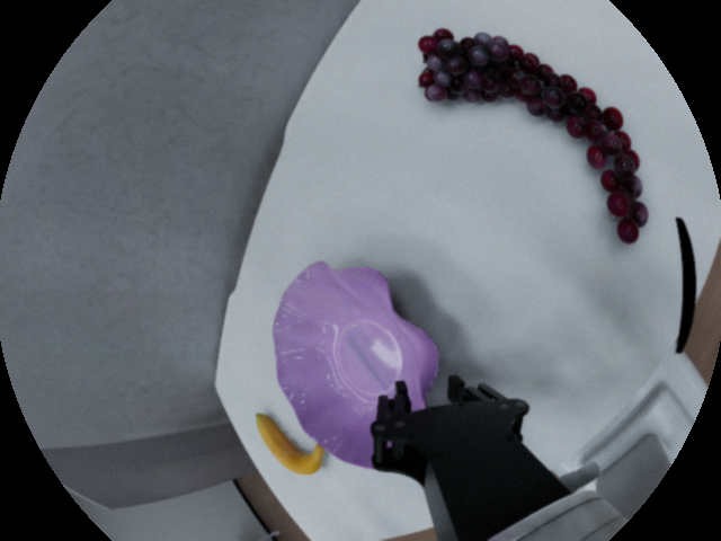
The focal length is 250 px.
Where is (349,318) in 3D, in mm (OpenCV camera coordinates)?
(-12, 55, 289)

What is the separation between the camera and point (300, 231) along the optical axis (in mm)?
360

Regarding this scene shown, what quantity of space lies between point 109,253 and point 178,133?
0.826 feet

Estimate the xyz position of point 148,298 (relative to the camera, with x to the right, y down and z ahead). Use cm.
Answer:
(-45.2, 5.9, 40.4)

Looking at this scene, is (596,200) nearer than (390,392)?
Yes

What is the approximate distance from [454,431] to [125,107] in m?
0.520

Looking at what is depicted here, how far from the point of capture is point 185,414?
0.672 meters

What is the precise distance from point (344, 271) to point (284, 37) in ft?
1.385

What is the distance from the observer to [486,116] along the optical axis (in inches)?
7.36

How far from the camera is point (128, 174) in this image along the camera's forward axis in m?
0.267

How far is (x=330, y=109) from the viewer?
32.6 centimetres

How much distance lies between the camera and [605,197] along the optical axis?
4.91 inches

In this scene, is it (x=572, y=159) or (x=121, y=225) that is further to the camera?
(x=121, y=225)

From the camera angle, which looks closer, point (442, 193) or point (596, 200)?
point (596, 200)

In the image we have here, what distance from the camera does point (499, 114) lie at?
0.178 m

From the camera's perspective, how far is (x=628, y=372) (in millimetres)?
106

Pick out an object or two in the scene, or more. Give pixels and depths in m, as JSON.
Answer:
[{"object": "yellow banana", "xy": [286, 452], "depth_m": 0.352}, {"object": "dark red grapes", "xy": [445, 54], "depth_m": 0.150}]

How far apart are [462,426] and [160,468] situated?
5.345ft
